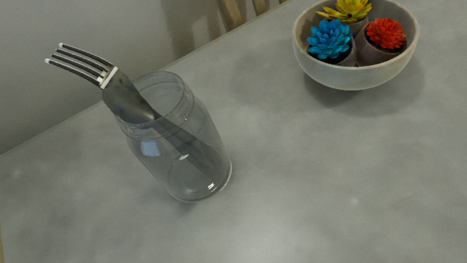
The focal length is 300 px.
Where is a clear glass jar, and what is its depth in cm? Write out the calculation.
Location: (173, 148)
Edge pixels: (142, 163), (207, 109)
Size in the image = sqrt((207 - 142)^2 + (163 - 109)^2) = 85 px
Actual size ≈ 7.6 cm
Distance = focal length * actual size / size in the image = 300 * 7.6 / 85 = 26.8 cm
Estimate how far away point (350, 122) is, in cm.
37.6
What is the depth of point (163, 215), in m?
0.34
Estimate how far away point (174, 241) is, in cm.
31.7
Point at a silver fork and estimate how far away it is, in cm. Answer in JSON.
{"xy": [114, 74], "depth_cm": 25.4}
